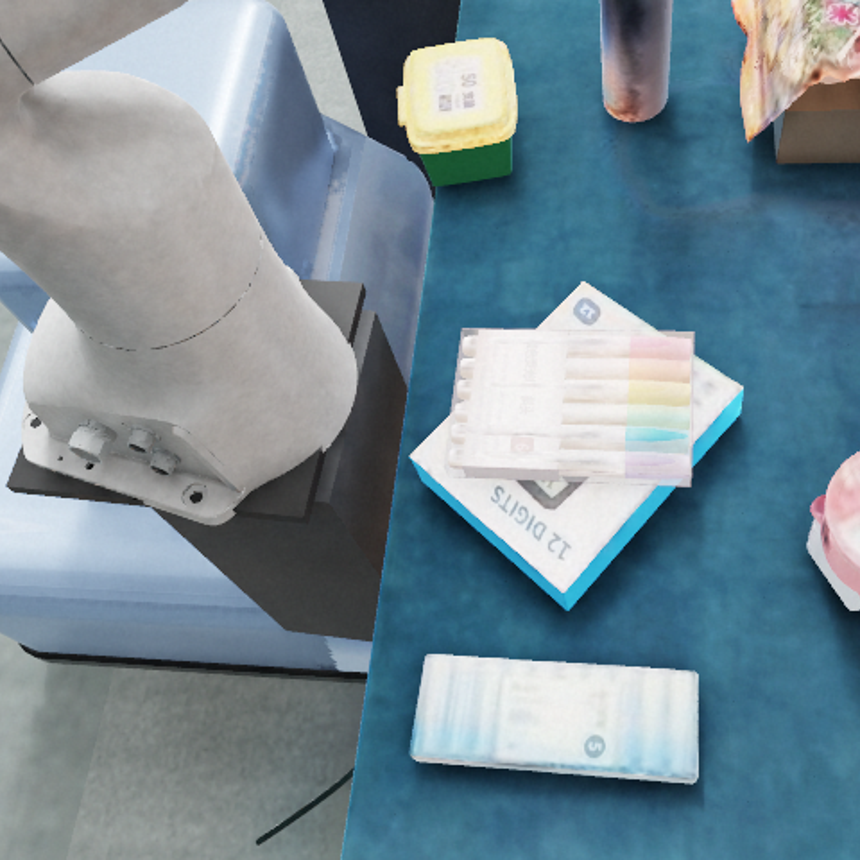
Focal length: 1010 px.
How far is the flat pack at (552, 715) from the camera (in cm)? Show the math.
True size ≈ 14.4 cm
Edges: (417, 705), (696, 727)
Size in the image = sqrt((696 - 417)^2 + (727 - 705)^2) = 280 px
Distance = focal length * true size / size in the image = 1010 * 14.4 / 280 = 51.9 cm
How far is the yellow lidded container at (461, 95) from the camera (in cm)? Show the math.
True size ≈ 9.5 cm
Edges: (448, 43), (468, 182)
Size in the image = sqrt((468 - 448)^2 + (182 - 43)^2) = 140 px
Distance = focal length * true size / size in the image = 1010 * 9.5 / 140 = 68.5 cm
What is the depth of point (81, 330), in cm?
52.5
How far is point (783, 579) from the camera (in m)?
0.555
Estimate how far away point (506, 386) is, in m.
0.580
